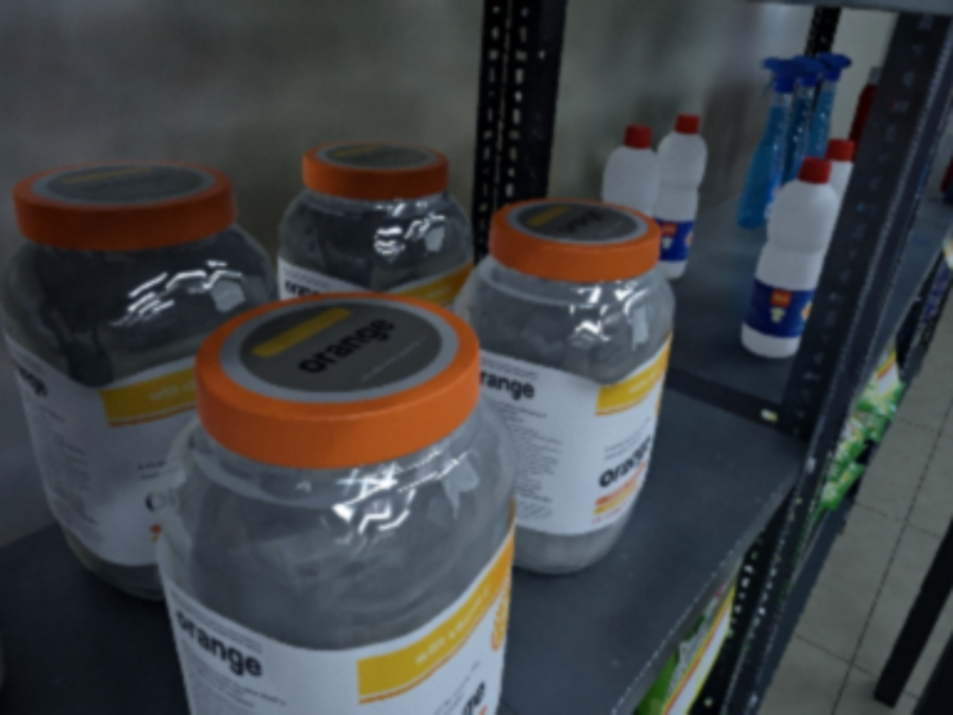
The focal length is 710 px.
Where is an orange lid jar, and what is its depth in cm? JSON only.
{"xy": [326, 584], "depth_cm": 23.0}
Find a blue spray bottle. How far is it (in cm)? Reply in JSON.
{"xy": [765, 189], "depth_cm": 121.4}
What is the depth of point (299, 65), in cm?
94.9
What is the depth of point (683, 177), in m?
0.930
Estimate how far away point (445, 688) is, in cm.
28.1
